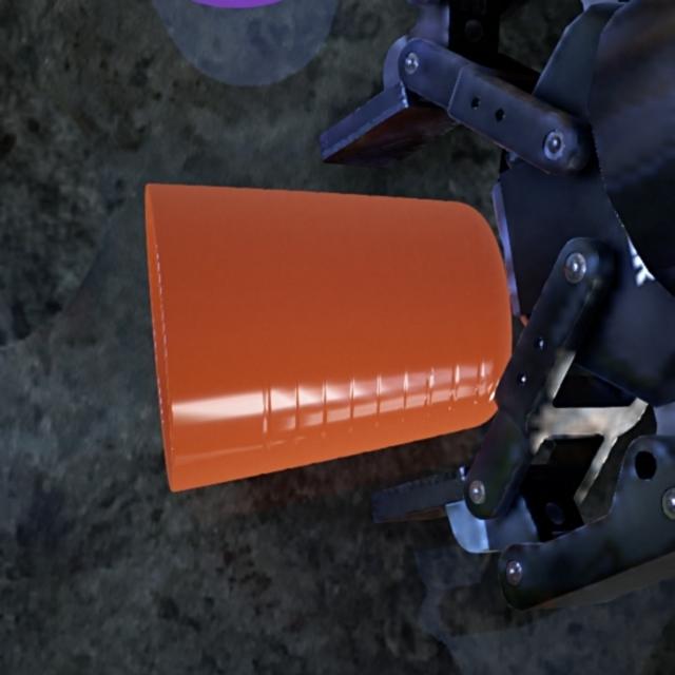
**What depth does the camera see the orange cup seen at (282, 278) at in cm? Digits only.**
34

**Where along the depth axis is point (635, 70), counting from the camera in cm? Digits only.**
25

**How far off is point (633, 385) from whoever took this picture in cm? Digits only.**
29

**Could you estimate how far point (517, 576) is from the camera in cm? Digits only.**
31

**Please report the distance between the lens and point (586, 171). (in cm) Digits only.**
30

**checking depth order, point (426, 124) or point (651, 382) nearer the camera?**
point (651, 382)

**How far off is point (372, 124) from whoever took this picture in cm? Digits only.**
36

